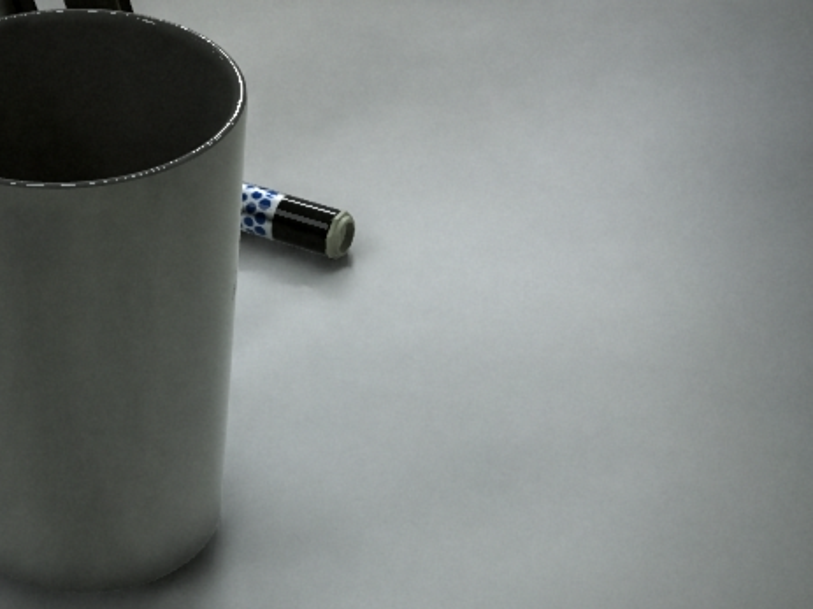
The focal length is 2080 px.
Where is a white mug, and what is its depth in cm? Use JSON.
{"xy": [57, 372], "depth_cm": 48.7}
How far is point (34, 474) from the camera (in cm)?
51.1
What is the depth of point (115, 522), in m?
0.52
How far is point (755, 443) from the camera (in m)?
0.59
